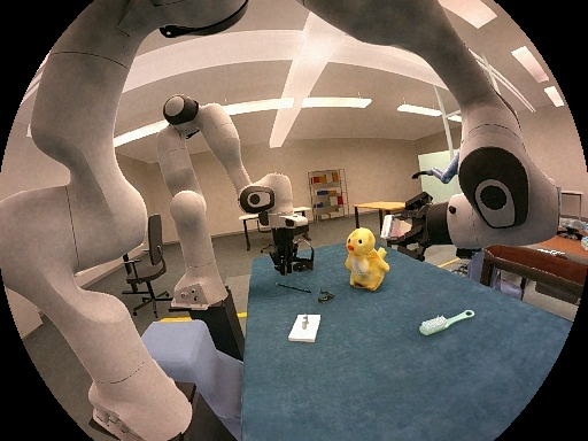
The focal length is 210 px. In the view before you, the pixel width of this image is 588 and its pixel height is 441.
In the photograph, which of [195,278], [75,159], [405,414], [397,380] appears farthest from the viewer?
[195,278]

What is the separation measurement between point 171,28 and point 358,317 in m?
0.675

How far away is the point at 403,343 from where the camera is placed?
1.105 ft

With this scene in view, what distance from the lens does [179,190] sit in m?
0.624

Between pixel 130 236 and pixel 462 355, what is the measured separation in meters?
0.590

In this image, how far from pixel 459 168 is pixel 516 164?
0.069 meters

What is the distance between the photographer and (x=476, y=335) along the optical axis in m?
0.267

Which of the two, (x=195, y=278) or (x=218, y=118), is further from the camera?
(x=195, y=278)

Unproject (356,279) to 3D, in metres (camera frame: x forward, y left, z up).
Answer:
(0.620, -0.201, -0.190)

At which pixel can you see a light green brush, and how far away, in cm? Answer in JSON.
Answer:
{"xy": [427, 326], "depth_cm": 34.3}

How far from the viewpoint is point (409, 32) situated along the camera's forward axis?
0.348 ft

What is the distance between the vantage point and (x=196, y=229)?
581mm

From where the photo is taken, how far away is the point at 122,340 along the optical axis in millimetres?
156

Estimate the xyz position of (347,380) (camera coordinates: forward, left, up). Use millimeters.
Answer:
(281, -96, -287)

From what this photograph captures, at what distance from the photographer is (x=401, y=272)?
679 millimetres

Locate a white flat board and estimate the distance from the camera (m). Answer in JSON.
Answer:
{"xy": [299, 333], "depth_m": 0.435}

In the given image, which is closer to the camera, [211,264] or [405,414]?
[405,414]

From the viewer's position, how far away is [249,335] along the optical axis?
1.490 ft

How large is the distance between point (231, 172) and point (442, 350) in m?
0.798

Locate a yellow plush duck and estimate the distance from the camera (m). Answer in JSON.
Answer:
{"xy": [368, 263], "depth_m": 0.586}
